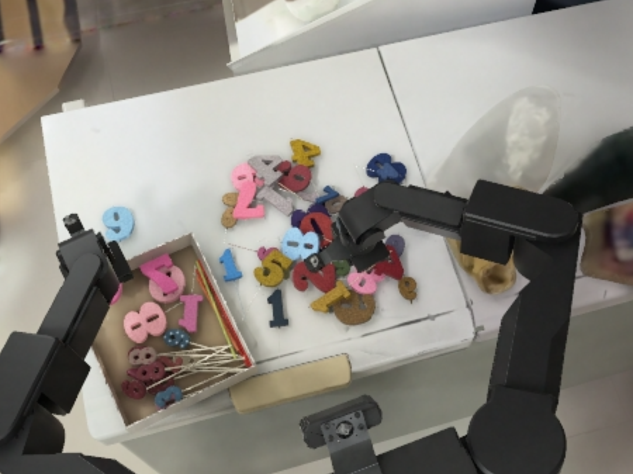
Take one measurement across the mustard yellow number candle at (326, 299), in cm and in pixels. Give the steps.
Actual span ≈ 8.0 cm
Edge pixels: (312, 309), (348, 286)
Span in pixels = √((348 - 312)² + (309 - 286)²) = 43 px
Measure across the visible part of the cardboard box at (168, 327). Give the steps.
Actual span ≈ 24.7 cm
Edge pixels: (97, 362), (224, 301)
Span in pixels = √((224 - 97)² + (362 - 301)²) = 141 px
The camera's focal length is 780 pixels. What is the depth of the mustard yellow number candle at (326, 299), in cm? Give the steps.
Distance = focal length · actual span / span in pixels = 780 · 8.0 / 43 = 145.1 cm
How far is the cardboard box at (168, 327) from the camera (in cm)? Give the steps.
Distance = focal length · actual span / span in pixels = 780 · 24.7 / 141 = 136.6 cm
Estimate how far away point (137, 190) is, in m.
1.561
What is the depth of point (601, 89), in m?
1.722
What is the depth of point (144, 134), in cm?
161.6
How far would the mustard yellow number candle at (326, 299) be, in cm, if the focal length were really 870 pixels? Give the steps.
Distance = focal length · actual span / span in pixels = 870 · 8.0 / 43 = 161.9 cm
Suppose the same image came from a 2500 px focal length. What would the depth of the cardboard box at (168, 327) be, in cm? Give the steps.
Distance = focal length · actual span / span in pixels = 2500 · 24.7 / 141 = 437.9 cm
